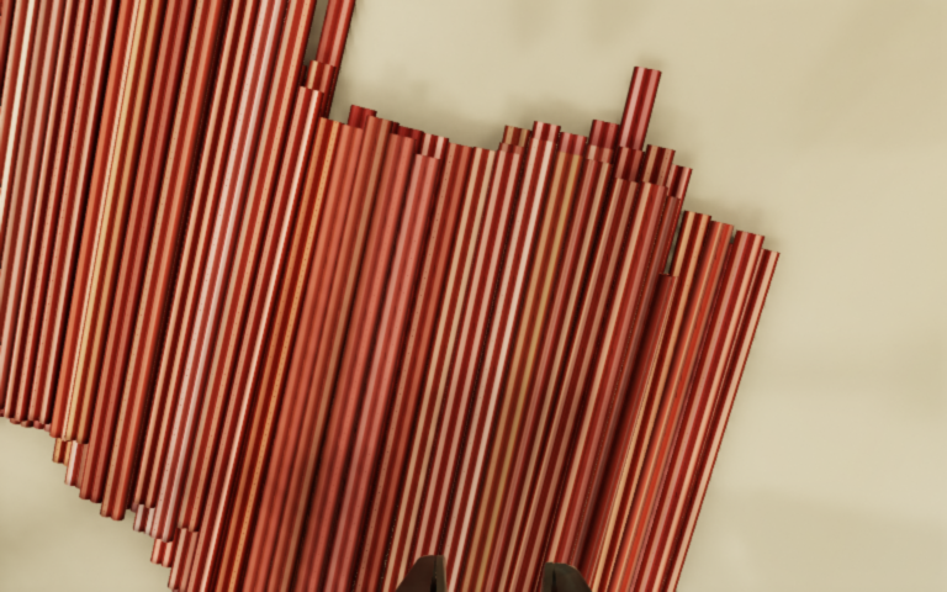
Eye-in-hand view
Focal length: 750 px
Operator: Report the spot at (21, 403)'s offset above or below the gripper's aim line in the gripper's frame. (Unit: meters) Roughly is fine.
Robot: Down 0.02 metres.
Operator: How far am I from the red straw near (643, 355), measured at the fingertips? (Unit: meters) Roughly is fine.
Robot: 0.08 metres.
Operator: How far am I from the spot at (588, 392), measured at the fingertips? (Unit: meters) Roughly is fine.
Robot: 0.07 metres.
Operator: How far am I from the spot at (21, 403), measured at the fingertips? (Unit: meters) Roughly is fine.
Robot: 0.14 metres.
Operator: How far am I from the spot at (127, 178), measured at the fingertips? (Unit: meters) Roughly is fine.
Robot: 0.12 metres.
